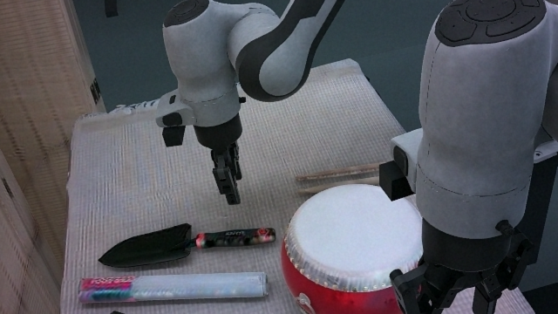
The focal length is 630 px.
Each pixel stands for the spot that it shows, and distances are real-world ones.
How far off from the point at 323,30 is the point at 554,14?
1.469 ft

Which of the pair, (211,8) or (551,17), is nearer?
(551,17)

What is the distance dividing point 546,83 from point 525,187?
0.288 feet

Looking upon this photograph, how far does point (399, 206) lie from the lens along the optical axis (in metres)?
0.971

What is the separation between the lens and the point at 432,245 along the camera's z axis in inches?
20.95

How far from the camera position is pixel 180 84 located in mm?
929

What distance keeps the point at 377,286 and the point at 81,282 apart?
0.495m

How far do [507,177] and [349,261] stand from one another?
0.460m

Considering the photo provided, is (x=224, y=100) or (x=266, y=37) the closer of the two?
(x=266, y=37)

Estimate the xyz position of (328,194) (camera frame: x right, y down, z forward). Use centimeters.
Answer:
(8.0, 6.0, 101.0)

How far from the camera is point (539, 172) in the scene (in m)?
1.266

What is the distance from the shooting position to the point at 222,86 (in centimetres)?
92.2

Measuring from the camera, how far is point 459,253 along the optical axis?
514 millimetres

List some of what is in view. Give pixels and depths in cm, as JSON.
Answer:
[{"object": "wooden drumstick", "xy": [322, 174], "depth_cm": 123.5}]

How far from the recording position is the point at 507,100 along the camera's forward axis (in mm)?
412

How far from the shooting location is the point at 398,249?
0.901 m

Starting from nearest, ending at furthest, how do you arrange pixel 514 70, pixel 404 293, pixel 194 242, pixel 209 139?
pixel 514 70, pixel 404 293, pixel 209 139, pixel 194 242

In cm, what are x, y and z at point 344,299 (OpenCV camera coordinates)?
(9.3, 20.1, 88.2)
